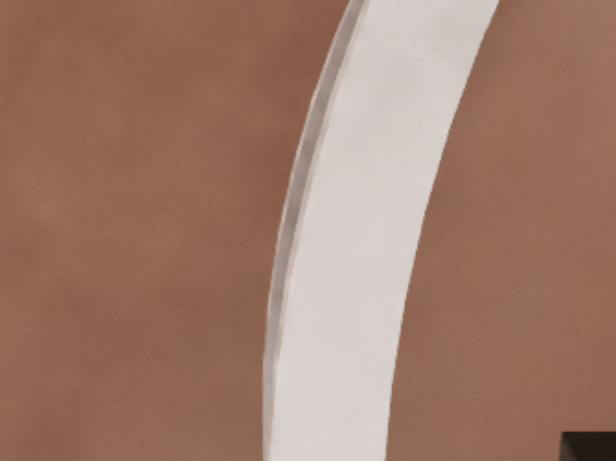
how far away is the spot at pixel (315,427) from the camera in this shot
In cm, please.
6.8 cm
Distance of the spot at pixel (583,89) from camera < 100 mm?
no
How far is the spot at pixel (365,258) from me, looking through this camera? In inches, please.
2.7 in
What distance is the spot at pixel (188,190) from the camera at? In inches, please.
8.9 in
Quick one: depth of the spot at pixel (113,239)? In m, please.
0.225 m
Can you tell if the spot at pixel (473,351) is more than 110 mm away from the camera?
yes
